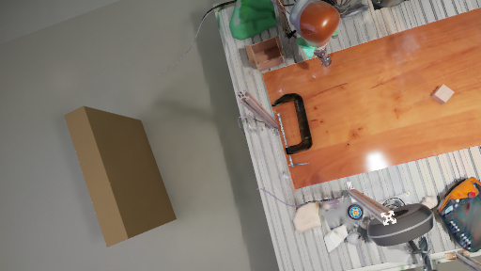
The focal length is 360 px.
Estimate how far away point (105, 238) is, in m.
1.960
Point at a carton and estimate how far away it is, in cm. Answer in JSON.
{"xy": [261, 56], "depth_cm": 180.9}
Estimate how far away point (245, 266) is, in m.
2.488
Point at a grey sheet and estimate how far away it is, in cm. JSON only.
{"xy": [341, 215], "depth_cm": 167.4}
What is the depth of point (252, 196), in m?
2.517
